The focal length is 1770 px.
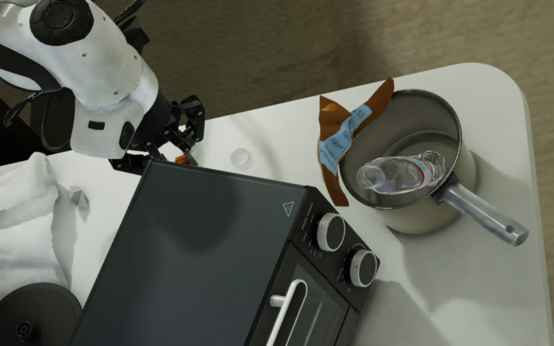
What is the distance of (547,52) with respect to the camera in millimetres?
3011

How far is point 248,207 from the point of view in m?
1.922

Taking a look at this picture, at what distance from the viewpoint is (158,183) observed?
6.503 feet

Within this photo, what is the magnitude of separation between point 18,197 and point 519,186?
2.099 ft

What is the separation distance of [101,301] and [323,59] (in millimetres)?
1316

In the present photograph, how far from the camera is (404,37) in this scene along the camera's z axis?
313.3 cm

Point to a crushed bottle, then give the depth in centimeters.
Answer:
(372,173), 201.4 centimeters

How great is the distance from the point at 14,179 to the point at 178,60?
105.5cm

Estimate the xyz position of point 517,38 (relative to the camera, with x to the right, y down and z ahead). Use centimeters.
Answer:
(41.4, -23.1, 304.6)

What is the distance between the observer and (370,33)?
3.164 m

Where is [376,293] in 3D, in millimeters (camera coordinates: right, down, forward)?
(116, 140, 2053)

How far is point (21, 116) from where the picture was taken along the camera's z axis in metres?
3.368

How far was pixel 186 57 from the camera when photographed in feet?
10.795

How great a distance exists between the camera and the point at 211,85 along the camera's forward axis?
10.623 ft

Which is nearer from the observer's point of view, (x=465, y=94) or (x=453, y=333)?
(x=453, y=333)

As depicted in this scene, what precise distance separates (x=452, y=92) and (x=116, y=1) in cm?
139.6

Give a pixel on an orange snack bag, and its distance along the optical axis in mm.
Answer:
(346, 123), 2021 mm

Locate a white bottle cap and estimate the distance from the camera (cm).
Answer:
[240, 159], 220.4 cm

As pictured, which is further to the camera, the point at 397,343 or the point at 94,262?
the point at 94,262

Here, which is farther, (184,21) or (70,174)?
(184,21)
